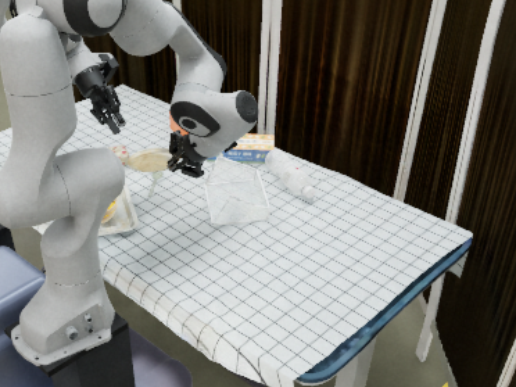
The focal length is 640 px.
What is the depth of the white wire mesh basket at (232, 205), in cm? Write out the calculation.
Actual span: about 16.0 cm
Edges: (205, 192), (263, 186)
Span in pixels = sqrt((263 - 205)^2 + (192 - 186)^2) = 58 px
Depth = focal length * actual span / span in pixels = 640 * 16.0 / 58 = 176.6 cm
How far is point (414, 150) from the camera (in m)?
2.263
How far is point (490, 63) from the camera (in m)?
1.539
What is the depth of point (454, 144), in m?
1.811
